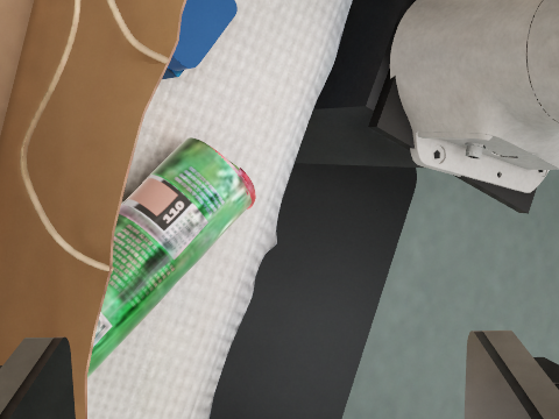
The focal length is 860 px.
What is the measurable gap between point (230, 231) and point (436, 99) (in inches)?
8.07

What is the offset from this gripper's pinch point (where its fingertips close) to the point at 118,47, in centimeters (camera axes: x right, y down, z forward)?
(-7.4, -10.7, 24.7)

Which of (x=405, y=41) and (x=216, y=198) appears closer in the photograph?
(x=216, y=198)

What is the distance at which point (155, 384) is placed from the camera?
649 mm

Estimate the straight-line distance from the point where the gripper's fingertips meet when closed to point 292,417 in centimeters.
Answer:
128.9

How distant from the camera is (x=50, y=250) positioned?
41.2 centimetres

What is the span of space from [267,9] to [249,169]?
5.00 inches

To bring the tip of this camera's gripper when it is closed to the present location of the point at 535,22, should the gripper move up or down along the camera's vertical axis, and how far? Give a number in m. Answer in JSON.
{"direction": "up", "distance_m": 0.167}

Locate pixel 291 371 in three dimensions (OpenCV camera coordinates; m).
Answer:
(0.020, 0.265, 1.397)

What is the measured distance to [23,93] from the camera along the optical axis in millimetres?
545

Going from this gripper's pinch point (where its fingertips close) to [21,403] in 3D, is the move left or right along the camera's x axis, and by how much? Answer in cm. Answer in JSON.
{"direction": "left", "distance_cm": 3.5}

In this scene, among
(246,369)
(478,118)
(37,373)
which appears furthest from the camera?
(246,369)

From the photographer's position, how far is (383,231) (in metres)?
1.476

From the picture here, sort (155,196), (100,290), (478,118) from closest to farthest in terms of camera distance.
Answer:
(100,290) → (155,196) → (478,118)

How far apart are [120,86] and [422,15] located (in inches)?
16.29

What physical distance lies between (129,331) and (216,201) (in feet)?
0.345

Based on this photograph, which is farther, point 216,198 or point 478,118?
point 478,118

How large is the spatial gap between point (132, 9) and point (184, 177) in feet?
0.670

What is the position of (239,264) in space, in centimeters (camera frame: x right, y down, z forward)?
(-3.2, 4.4, 68.0)

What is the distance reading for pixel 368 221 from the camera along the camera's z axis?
1457mm

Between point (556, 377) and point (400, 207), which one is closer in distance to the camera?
point (556, 377)

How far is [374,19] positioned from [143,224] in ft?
1.075

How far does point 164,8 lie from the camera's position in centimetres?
35.9

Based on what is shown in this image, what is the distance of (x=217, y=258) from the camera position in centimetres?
67.0

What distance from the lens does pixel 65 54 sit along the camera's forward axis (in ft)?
1.167

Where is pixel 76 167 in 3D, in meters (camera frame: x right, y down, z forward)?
(-0.096, -0.020, 0.406)

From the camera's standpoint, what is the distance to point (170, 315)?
652 mm
